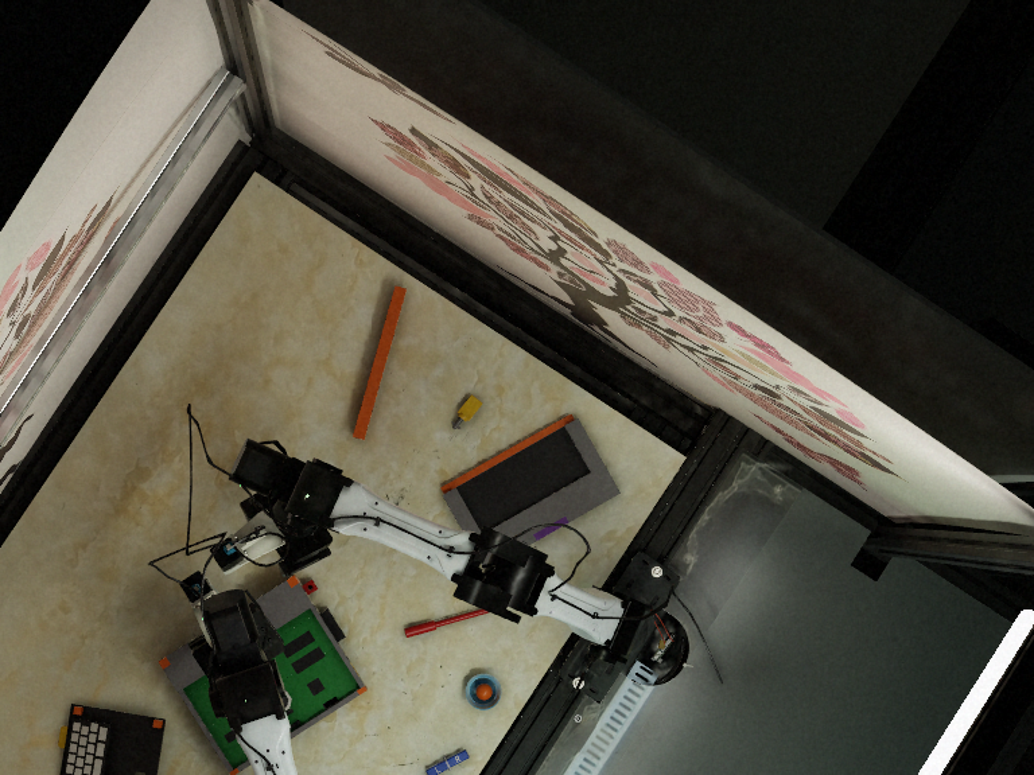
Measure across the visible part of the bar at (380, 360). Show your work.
True size: about 21.1 cm
Opposite edges: (358, 438), (401, 287)
Size in pixels = sqrt((401 - 358)^2 + (438 - 287)^2) = 157 px
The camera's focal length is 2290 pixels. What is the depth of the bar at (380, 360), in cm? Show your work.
Depth = focal length * true size / size in pixels = 2290 * 21.1 / 157 = 307.8 cm
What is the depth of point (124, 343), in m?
3.084
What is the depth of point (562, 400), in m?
3.097
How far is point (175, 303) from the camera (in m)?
3.074
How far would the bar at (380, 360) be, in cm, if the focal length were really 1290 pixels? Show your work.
Depth = focal length * true size / size in pixels = 1290 * 21.1 / 157 = 173.4 cm
